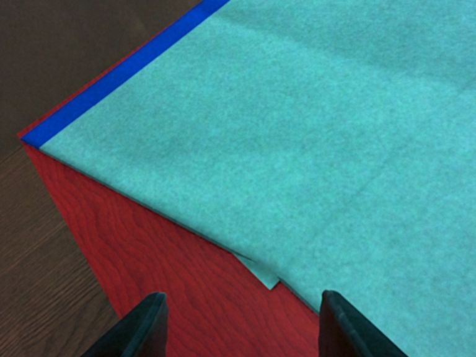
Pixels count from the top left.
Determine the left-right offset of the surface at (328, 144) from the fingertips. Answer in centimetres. Right 4.7 centimetres.
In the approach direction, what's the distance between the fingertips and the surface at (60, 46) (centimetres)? 37.9 centimetres.
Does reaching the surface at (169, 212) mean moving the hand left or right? Left.
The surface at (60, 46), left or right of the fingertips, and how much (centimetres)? Left 20.5 centimetres.
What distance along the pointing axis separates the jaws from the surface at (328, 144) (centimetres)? 13.4 centimetres.
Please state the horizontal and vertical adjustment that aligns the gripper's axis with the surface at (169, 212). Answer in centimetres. Left 4.2 centimetres; down 3.8 centimetres.
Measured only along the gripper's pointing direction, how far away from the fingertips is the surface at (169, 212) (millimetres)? 122 millimetres.
